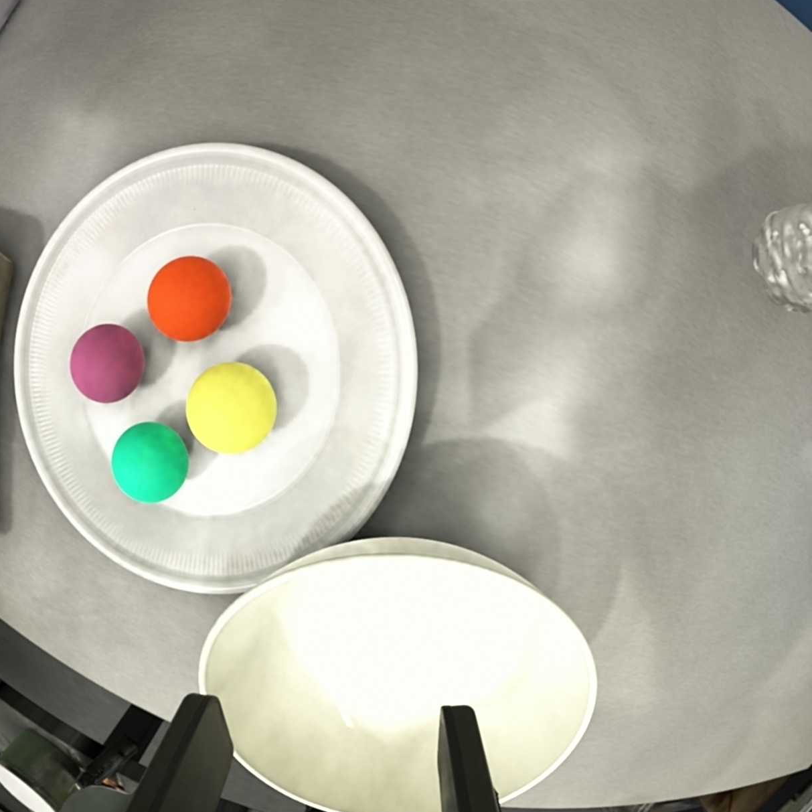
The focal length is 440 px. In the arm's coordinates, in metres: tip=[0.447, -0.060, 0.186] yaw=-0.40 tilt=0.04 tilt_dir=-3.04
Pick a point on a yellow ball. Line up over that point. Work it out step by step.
Yellow ball: at (231, 423)
Spot straight below the gripper: (362, 550)
Gap right in the image ≈ -0.053 m
Gap up in the image ≈ 0.046 m
Image right, in the arm's axes = (cos(yaw), sin(yaw)) = (cos(-0.40), sin(-0.40)) = (0.921, -0.389)
Image up, in the arm's axes = (-sin(yaw), cos(yaw)) = (0.389, 0.921)
Move = gap right × image right + gap up × image up = -0.053 × (0.921, -0.389) + 0.046 × (0.389, 0.921) = (-0.031, 0.063) m
New position = tip + move = (0.447, -0.060) + (-0.031, 0.063) = (0.416, 0.003) m
Length of the move = √((-0.031)² + 0.063²) = 0.070 m
Lined up before moving (within 0.02 m)? 0.070 ≥ 0.02, so no
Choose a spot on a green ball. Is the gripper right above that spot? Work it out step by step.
Green ball: at (136, 461)
Spot straight below the gripper: (362, 550)
Gap right in the image ≈ -0.103 m
Gap up in the image ≈ 0.028 m
Image right, in the arm's axes = (cos(yaw), sin(yaw)) = (cos(-0.40), sin(-0.40)) = (0.921, -0.389)
Image up, in the arm's axes = (-sin(yaw), cos(yaw)) = (0.389, 0.921)
Move = gap right × image right + gap up × image up = -0.103 × (0.921, -0.389) + 0.028 × (0.389, 0.921) = (-0.084, 0.066) m
New position = tip + move = (0.447, -0.060) + (-0.084, 0.066) = (0.363, 0.006) m
Length of the move = √((-0.084)² + 0.066²) = 0.107 m
Lined up (within 0.02 m)? 0.107 ≥ 0.02, so no
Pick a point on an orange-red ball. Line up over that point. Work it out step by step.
Orange-red ball: at (197, 302)
Spot straight below the gripper: (362, 550)
Gap right in the image ≈ -0.069 m
Gap up in the image ≈ 0.096 m
Image right, in the arm's axes = (cos(yaw), sin(yaw)) = (cos(-0.40), sin(-0.40)) = (0.921, -0.389)
Image up, in the arm's axes = (-sin(yaw), cos(yaw)) = (0.389, 0.921)
Move = gap right × image right + gap up × image up = -0.069 × (0.921, -0.389) + 0.096 × (0.389, 0.921) = (-0.026, 0.115) m
New position = tip + move = (0.447, -0.060) + (-0.026, 0.115) = (0.421, 0.055) m
Length of the move = √((-0.026)² + 0.115²) = 0.118 m
Lined up before moving (within 0.02 m)? 0.118 ≥ 0.02, so no
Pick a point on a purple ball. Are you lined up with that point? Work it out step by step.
Purple ball: at (110, 359)
Spot straight below the gripper: (362, 550)
Gap right in the image ≈ -0.116 m
Gap up in the image ≈ 0.075 m
Image right, in the arm's axes = (cos(yaw), sin(yaw)) = (cos(-0.40), sin(-0.40)) = (0.921, -0.389)
Image up, in the arm's axes = (-sin(yaw), cos(yaw)) = (0.389, 0.921)
Move = gap right × image right + gap up × image up = -0.116 × (0.921, -0.389) + 0.075 × (0.389, 0.921) = (-0.078, 0.114) m
New position = tip + move = (0.447, -0.060) + (-0.078, 0.114) = (0.369, 0.054) m
Length of the move = √((-0.078)² + 0.114²) = 0.138 m
Lined up (within 0.02 m)? 0.138 ≥ 0.02, so no
